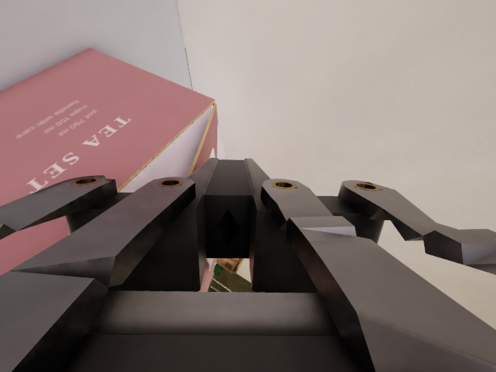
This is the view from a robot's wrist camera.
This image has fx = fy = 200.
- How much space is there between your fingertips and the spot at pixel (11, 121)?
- about 14 centimeters
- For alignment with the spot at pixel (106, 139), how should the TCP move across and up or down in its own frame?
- left: 7 centimeters, up: 2 centimeters
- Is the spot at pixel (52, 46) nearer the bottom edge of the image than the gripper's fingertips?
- nope
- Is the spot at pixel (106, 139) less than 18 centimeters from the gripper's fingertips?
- yep
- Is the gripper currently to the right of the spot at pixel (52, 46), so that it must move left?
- yep
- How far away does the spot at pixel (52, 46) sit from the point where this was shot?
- about 15 centimeters
